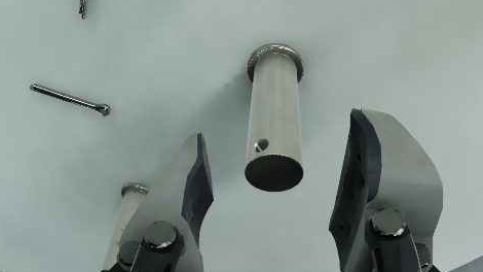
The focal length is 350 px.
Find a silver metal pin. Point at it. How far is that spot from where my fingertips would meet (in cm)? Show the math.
Where the fingertips would meet: at (272, 139), depth ≈ 12.8 cm
Silver metal pin: at (265, 137), depth ≈ 11.4 cm
Forward = object depth - fingertip depth = 11.4 - 12.8 = -1.4 cm
Right of the fingertips ≈ -0.2 cm
Down from the fingertips ≈ -0.2 cm
Distance = sqrt(forward^2 + right^2 + down^2) = sqrt((-1.4)^2 + (-0.2)^2 + (-0.2)^2) = 1.4 cm
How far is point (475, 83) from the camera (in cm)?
17.1
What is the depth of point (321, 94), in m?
0.175
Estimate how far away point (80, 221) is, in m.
0.254
